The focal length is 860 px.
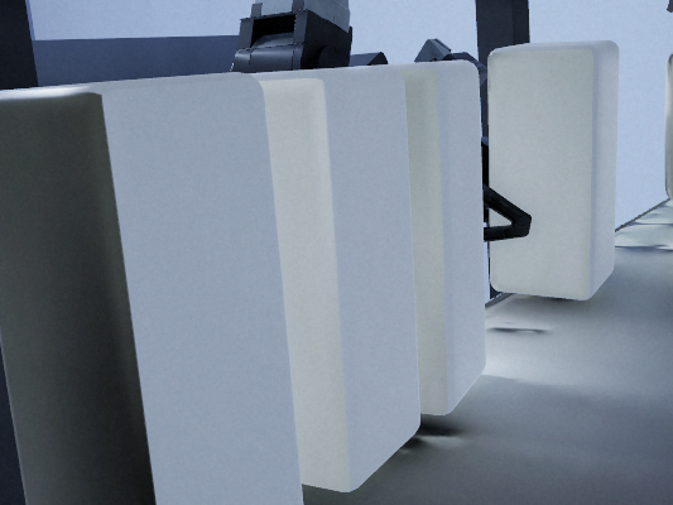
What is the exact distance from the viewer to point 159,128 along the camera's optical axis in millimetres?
245

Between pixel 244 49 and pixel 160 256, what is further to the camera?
pixel 244 49

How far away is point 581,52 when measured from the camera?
53.0 centimetres

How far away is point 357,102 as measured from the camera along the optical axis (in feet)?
1.057

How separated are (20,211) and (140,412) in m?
0.071

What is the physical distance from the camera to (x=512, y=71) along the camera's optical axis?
21.81 inches

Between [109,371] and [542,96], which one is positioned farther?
[542,96]

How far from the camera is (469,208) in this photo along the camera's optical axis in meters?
0.415

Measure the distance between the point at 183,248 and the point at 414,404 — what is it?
165mm

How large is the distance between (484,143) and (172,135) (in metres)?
0.439

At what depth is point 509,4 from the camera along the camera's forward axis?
0.890 meters

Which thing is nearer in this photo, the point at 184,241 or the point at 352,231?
the point at 184,241

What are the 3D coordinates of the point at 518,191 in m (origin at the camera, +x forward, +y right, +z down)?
(0.573, 0.121, -0.041)

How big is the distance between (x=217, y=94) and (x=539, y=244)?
0.358 meters

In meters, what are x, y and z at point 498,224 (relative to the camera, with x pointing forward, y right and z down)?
(0.586, 0.110, -0.019)

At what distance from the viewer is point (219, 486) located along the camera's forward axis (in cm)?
27.4

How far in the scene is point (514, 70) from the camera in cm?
55.3

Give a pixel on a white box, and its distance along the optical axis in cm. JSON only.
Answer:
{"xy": [576, 120], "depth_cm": 54.1}
